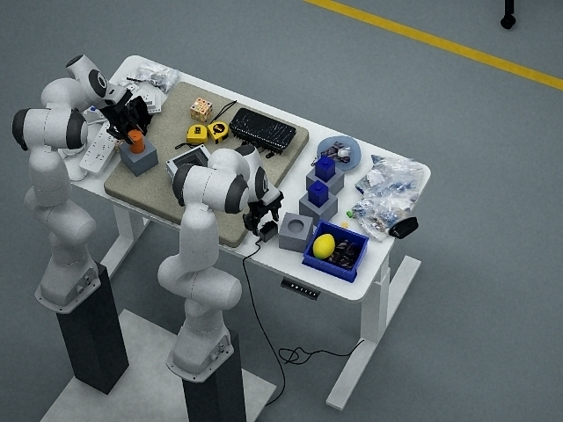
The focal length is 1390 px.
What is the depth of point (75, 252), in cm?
429.1
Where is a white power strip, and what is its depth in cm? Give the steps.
Pixel: (103, 151)
Edges: (90, 144), (111, 157)
Apparent size = √((111 - 90)² + (157 - 144)²) = 25 px
Real size ≈ 8.7 cm
Depth = focal length × real size / apparent size = 1390 × 8.7 / 25 = 483.7 cm
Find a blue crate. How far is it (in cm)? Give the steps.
Pixel: (316, 263)
Edges: (310, 241), (361, 261)
Apparent size = √((361 - 310)² + (261 - 241)²) = 55 px
Real size ≈ 17.7 cm
Depth = focal length × real size / apparent size = 1390 × 17.7 / 55 = 447.3 cm
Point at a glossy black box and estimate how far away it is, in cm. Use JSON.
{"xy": [252, 129], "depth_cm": 466.6}
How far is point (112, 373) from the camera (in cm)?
491.3
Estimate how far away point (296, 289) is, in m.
4.47
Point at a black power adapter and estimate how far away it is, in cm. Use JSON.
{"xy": [266, 236], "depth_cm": 449.8}
